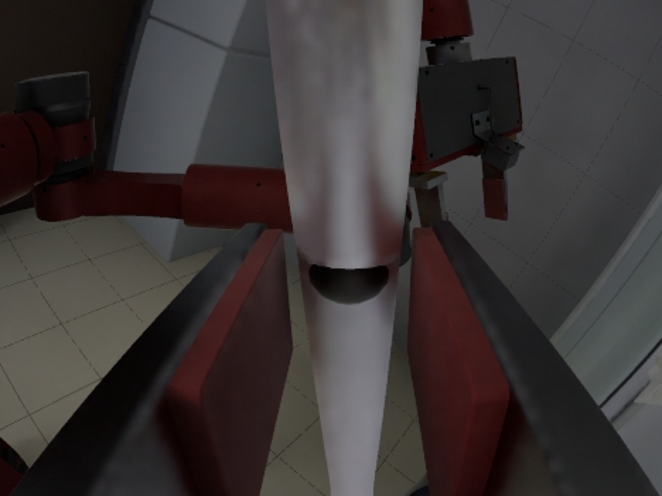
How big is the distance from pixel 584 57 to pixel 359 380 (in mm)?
1793

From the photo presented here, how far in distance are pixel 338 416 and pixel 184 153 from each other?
178.5cm

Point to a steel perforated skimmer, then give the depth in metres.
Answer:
(359, 85), 0.045 metres

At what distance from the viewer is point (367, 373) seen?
0.275 ft

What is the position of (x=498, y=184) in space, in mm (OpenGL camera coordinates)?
(160, 62, -390)

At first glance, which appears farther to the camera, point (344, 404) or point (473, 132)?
point (473, 132)

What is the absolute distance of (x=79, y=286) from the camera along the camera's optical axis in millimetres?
1603

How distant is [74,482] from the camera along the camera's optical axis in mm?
20

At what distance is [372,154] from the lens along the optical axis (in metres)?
0.05

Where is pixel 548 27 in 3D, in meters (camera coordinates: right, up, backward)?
(0.853, 0.891, -1.415)

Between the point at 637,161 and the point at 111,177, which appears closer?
the point at 111,177

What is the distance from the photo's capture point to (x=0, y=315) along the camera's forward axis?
4.236ft

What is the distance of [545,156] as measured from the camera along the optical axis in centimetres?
155.8

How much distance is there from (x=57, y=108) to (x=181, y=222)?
1531mm

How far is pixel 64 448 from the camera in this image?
23 mm

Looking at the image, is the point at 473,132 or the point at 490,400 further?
the point at 473,132

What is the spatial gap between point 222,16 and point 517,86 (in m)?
1.43

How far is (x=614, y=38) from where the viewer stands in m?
1.28
